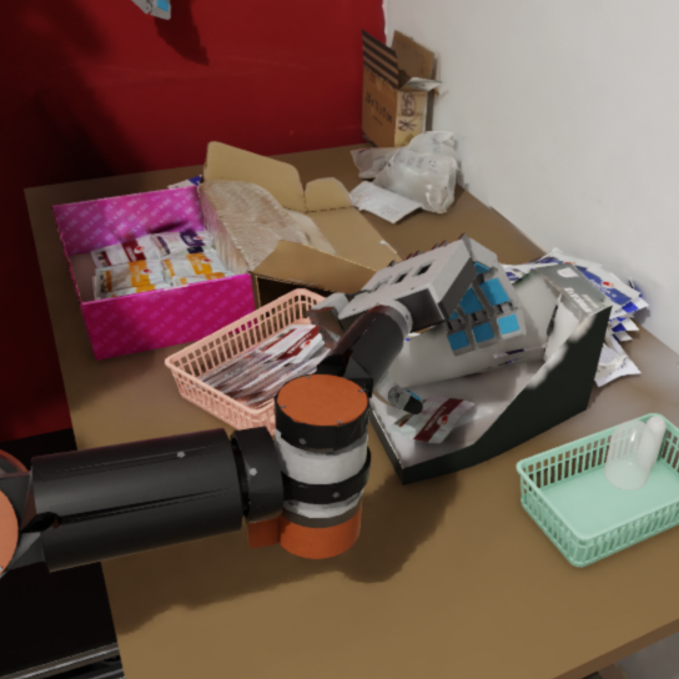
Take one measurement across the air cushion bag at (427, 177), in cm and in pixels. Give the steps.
Real span ≈ 13.3 cm
Opposite edges: (390, 159), (454, 191)
Span in pixels = √((454 - 390)² + (191 - 159)²) = 72 px
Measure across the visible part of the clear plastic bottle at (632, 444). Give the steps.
Real span ≈ 8.0 cm
Opposite edges: (621, 489), (639, 420)
Span in pixels = √((639 - 621)² + (489 - 420)²) = 71 px
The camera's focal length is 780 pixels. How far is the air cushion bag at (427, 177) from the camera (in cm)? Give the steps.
Distance from the camera = focal length × real span / span in pixels = 780 × 13.3 / 72 = 144.1 cm
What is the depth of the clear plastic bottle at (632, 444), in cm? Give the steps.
Distance from the camera = focal length × real span / span in pixels = 780 × 8.0 / 71 = 87.9 cm
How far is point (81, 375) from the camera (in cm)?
97.4
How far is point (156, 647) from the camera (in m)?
0.670
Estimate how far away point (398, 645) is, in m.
0.681
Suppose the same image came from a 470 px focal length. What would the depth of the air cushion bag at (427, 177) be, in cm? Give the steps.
Distance from the camera = focal length × real span / span in pixels = 470 × 13.3 / 72 = 86.8 cm
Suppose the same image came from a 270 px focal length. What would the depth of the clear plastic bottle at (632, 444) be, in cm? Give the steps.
Distance from the camera = focal length × real span / span in pixels = 270 × 8.0 / 71 = 30.4 cm
